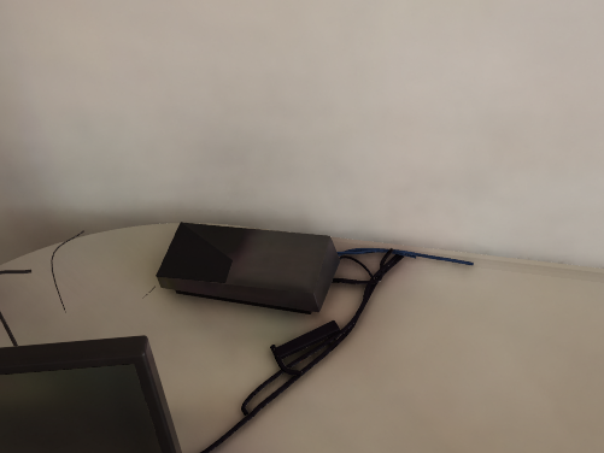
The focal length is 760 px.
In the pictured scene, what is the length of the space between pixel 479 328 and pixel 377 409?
0.20 m

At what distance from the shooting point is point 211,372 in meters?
1.11

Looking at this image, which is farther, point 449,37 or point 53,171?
point 53,171

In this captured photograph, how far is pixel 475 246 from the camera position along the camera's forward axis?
1196 mm

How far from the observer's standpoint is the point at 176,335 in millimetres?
1163

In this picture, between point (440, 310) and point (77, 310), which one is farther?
point (77, 310)

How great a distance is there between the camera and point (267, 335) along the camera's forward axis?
1143 millimetres

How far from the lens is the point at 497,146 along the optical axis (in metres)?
1.03

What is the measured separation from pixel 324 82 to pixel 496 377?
0.47 meters

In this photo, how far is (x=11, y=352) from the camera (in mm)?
740

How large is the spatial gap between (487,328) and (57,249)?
2.407 ft

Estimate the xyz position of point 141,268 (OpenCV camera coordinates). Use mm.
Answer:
(-267, 69, 1263)

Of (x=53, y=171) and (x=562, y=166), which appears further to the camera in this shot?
(x=53, y=171)

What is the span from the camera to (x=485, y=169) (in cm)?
106.7

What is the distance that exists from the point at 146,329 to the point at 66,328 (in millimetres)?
131

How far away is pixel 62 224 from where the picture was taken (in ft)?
4.76

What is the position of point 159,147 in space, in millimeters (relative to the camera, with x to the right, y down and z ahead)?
(-226, -126, 1209)
